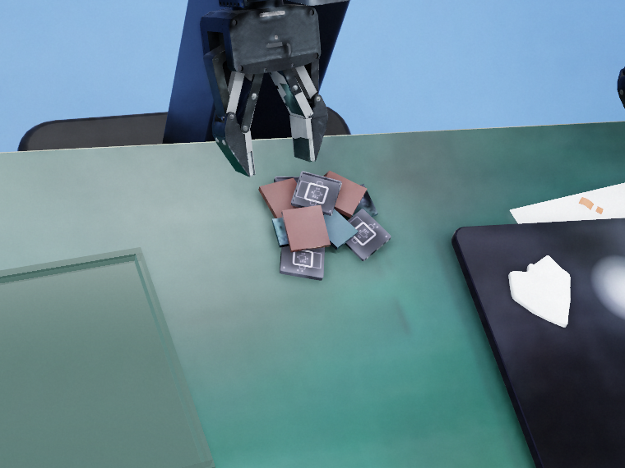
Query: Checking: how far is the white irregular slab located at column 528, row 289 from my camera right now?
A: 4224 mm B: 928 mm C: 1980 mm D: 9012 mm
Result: B: 928 mm
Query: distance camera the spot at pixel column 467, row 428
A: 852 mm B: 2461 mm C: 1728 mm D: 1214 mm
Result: A: 852 mm
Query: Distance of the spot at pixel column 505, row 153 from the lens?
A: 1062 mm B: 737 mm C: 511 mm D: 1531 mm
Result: A: 1062 mm
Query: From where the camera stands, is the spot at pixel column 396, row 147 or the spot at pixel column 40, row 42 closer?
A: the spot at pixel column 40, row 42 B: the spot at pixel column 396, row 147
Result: B: the spot at pixel column 396, row 147
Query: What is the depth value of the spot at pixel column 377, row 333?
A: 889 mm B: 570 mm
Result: A: 889 mm
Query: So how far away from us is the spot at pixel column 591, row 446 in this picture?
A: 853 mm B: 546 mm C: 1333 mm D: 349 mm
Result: A: 853 mm
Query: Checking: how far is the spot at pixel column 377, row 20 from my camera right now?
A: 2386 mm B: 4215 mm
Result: A: 2386 mm
